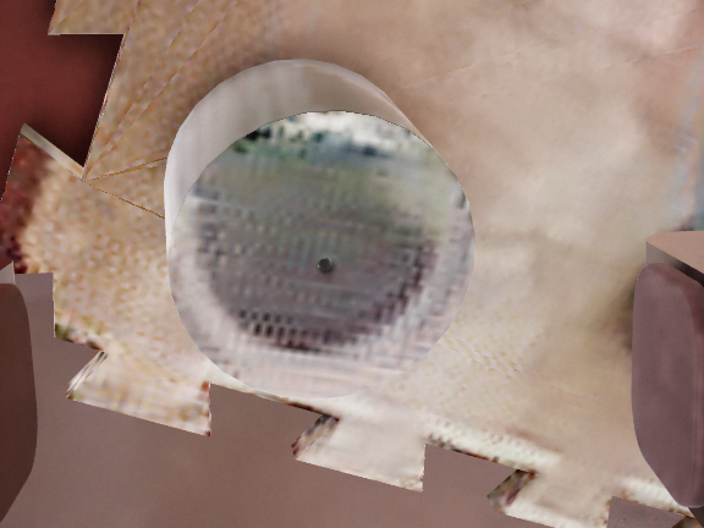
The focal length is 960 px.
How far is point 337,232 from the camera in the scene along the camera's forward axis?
8.05 inches

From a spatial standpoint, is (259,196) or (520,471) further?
(520,471)

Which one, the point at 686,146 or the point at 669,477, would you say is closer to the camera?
the point at 669,477

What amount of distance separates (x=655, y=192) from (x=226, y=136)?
13.4 cm

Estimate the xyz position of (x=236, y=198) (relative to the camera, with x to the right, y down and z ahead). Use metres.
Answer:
(-0.024, -0.013, 0.197)

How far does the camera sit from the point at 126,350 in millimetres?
262

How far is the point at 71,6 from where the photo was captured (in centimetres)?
22.3

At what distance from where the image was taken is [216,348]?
0.210m

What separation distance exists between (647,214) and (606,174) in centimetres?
1.9

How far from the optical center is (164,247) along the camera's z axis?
252 mm

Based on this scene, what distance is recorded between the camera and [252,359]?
213 millimetres

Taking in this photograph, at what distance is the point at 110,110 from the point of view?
0.235 meters

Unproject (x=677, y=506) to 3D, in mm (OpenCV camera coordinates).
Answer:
(108, 80, 324)

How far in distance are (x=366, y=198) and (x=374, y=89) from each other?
3.9cm

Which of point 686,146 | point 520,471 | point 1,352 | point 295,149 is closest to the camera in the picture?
point 1,352

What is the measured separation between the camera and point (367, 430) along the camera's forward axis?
0.288m

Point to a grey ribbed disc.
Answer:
(312, 236)

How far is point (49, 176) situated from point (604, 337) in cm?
16.6
